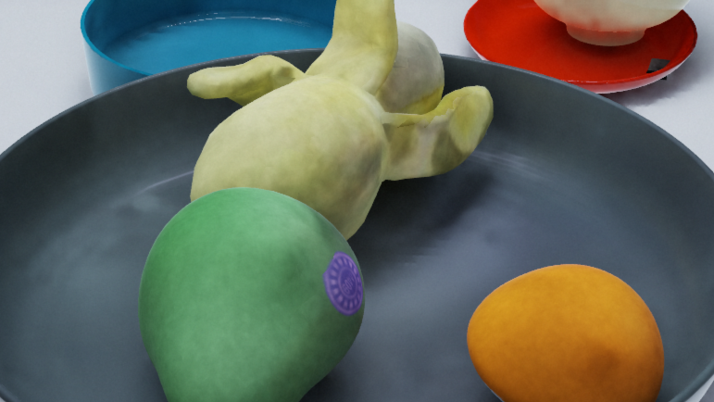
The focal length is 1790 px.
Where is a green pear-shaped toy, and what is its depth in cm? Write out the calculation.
Position in the image: (208, 337)
Edges: (164, 392), (322, 215)
Apparent size = sqrt((322 - 164)^2 + (392 - 215)^2) = 237 px
Actual size: about 7.1 cm
Distance = focal length * actual size / apparent size = 1790 * 7.1 / 237 = 53.6 cm
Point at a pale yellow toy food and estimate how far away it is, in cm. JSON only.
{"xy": [300, 153], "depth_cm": 56.0}
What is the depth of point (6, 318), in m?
0.563
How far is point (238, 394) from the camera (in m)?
0.488
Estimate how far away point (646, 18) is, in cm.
70.4
